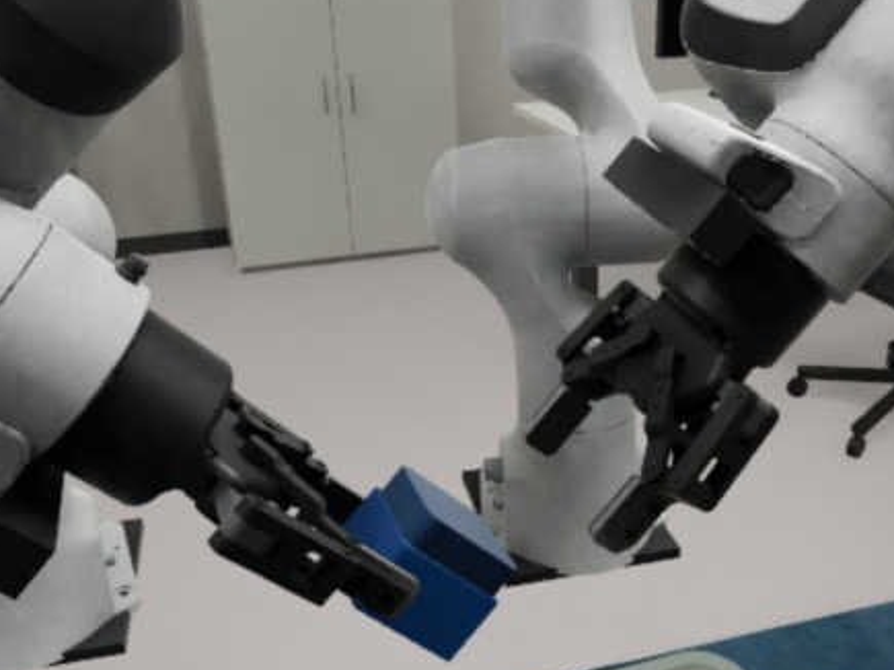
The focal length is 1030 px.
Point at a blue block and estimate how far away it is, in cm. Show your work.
Pixel: (410, 539)
Edge pixels: (350, 515), (491, 612)
Span in the image = √((491 - 350)² + (612 - 515)²) = 171 px
Physical span ≈ 8.7 cm
Distance from the camera = focal length × physical span / span in the image = 1030 × 8.7 / 171 = 52.4 cm
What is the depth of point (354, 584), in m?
0.457
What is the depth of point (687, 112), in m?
0.471
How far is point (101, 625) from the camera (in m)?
0.888
